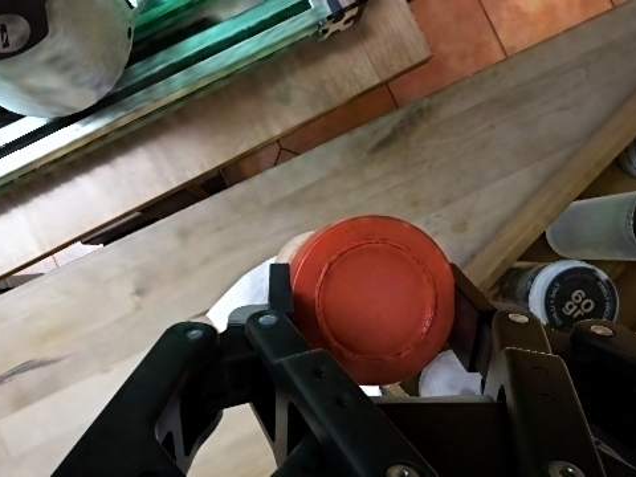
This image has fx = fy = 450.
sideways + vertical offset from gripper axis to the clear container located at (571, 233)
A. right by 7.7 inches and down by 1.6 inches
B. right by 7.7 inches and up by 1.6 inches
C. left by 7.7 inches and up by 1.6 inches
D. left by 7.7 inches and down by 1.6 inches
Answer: A. right by 7.7 inches and down by 1.6 inches
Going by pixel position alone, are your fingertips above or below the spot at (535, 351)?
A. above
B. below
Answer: A. above
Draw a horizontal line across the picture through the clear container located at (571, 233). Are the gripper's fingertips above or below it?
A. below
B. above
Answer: A. below
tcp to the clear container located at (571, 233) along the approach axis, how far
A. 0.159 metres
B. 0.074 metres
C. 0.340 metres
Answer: A. 0.159 metres
